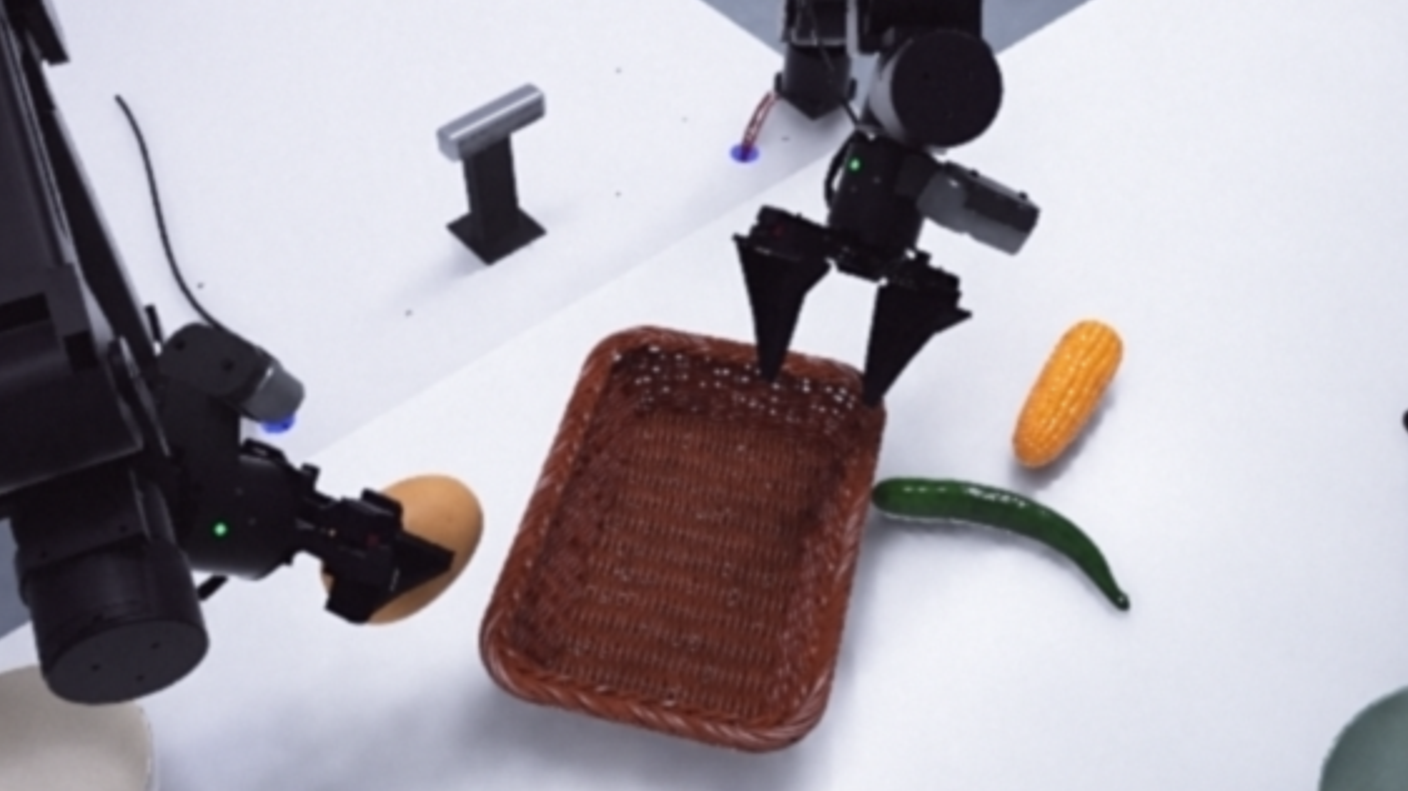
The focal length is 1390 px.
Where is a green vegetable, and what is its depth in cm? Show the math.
Position in the image: (903, 499)
Edges: (887, 478), (1109, 568)
Span in pixels = √((1109 - 887)² + (568 - 478)²) = 240 px
Actual span ≈ 15.5 cm
Depth = focal length × actual span / span in pixels = 1390 × 15.5 / 240 = 89.8 cm
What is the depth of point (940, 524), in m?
0.94
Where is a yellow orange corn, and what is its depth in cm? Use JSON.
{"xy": [1048, 406], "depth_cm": 95.7}
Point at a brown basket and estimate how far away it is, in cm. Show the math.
Position in the image: (740, 679)
Edges: (528, 501), (856, 569)
Span in pixels = √((856 - 528)² + (569 - 501)²) = 335 px
Actual span ≈ 20.6 cm
Depth = focal length × actual span / span in pixels = 1390 × 20.6 / 335 = 85.5 cm
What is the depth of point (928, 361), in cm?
103.5
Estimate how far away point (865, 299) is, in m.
1.07
